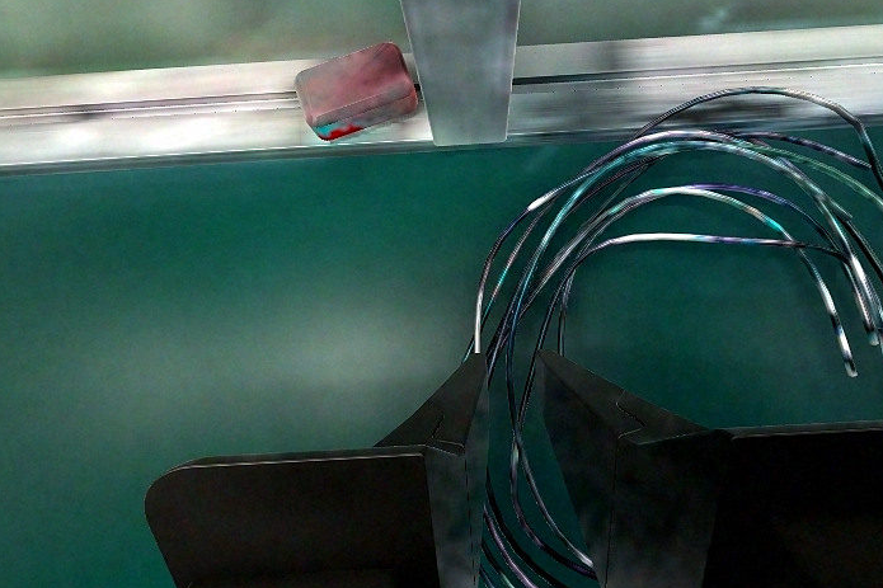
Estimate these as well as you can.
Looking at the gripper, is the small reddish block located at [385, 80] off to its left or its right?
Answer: left
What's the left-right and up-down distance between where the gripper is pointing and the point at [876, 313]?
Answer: right: 0.118 m; up: 0.013 m
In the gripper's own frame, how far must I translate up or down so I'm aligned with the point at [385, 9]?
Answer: up: 0.128 m
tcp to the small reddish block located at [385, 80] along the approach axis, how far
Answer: approx. 0.051 m
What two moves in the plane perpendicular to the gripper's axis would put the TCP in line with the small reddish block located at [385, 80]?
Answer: left: 0.042 m; up: 0.086 m
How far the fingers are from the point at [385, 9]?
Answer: approx. 0.176 m
